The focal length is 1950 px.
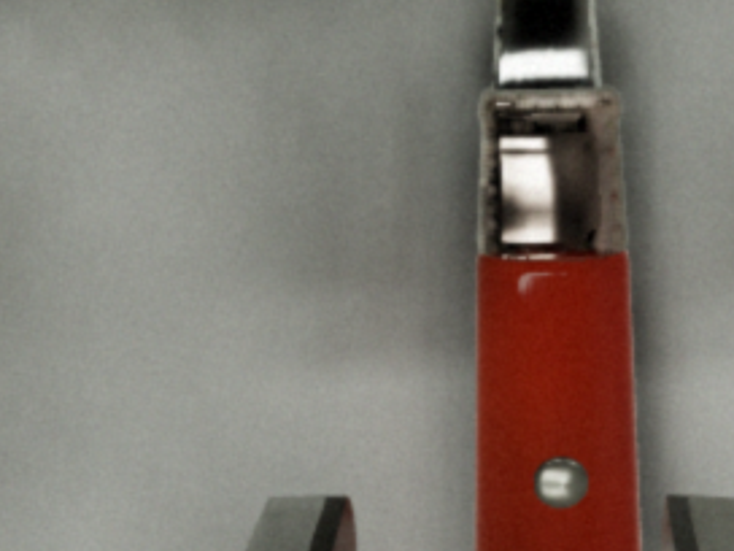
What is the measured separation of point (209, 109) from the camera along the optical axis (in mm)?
176

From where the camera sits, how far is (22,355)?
184 mm

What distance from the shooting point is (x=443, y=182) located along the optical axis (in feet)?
0.58

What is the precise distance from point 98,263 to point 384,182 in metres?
0.03

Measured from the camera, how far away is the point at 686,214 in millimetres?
175

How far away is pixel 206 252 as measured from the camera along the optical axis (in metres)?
0.18

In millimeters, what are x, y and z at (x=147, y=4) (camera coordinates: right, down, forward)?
(-19, -24, 173)

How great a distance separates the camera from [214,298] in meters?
0.18

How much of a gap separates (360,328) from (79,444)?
0.03 metres

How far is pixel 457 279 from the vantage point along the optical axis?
0.18 metres

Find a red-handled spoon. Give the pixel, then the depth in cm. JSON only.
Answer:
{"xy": [565, 249], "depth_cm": 16.7}

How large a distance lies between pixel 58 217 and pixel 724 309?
61 mm

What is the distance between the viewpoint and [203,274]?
0.18 metres

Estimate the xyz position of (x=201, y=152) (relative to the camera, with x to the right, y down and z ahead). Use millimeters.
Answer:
(-15, -11, 177)
